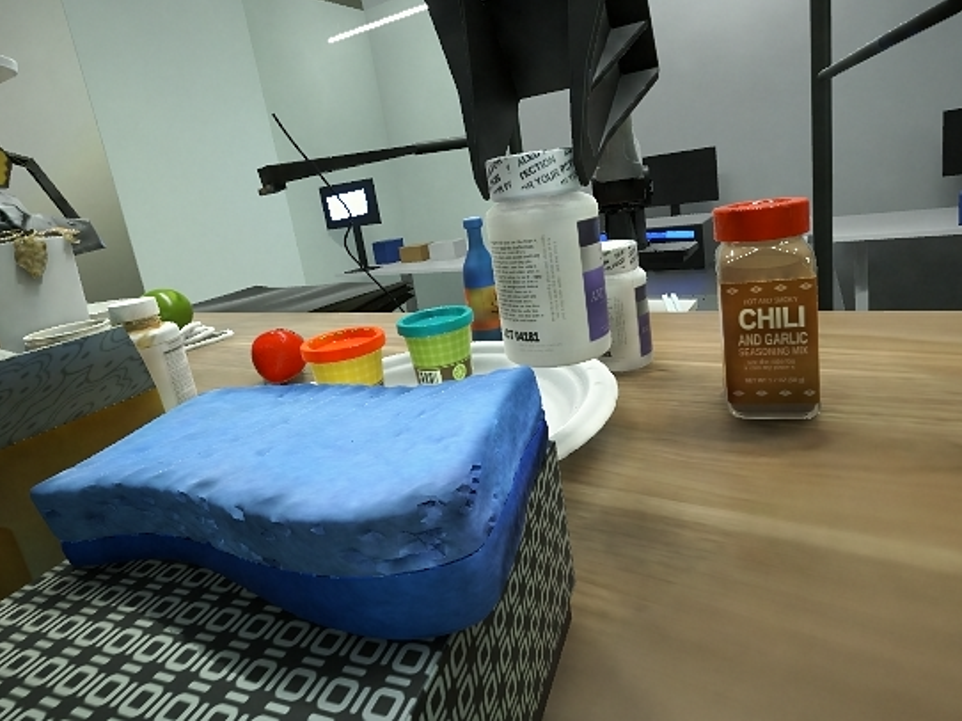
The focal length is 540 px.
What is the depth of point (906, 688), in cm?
13.4
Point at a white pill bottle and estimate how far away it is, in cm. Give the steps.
Location: (565, 235)
Opposite edges: (539, 197), (563, 365)
Size in pixels = sqrt((563 - 539)**2 + (365 - 197)**2) = 170 px
Actual size ~ 6.5 cm
Depth = focal length * actual size / size in pixels = 540 * 6.5 / 170 = 20.6 cm
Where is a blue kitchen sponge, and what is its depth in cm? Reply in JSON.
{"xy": [394, 501], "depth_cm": 9.2}
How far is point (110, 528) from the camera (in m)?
0.125
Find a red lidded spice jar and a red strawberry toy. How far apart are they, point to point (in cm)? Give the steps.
Red lidded spice jar: pixel (774, 286), depth ~ 25.7 cm
Red strawberry toy: pixel (277, 359), depth ~ 43.8 cm
Gap across the image ~ 31.6 cm
Depth gap = 43.8 - 25.7 = 18.1 cm
Straight-line distance = sqrt(gap across the image**2 + depth gap**2) = sqrt(31.6**2 + 18.1**2) = 36.4 cm
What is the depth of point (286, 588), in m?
0.100
